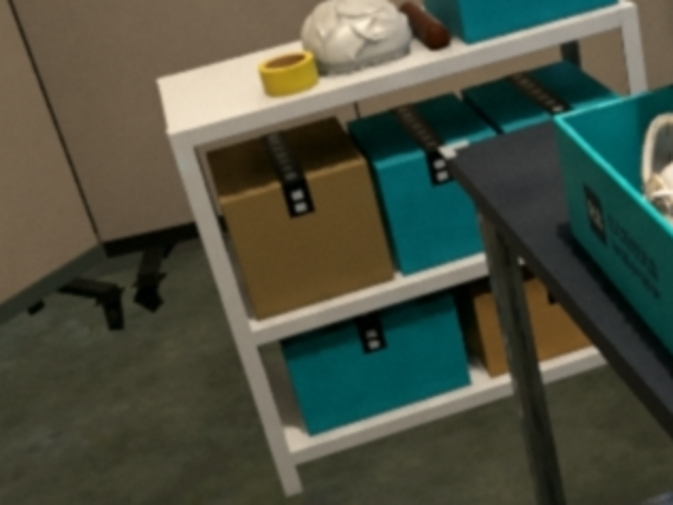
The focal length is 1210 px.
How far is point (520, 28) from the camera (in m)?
2.266
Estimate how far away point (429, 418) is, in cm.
252.9
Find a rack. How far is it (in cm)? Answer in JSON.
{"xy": [235, 103], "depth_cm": 222.6}
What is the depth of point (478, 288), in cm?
250.5
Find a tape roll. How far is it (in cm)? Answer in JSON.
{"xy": [282, 69], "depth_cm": 217.8}
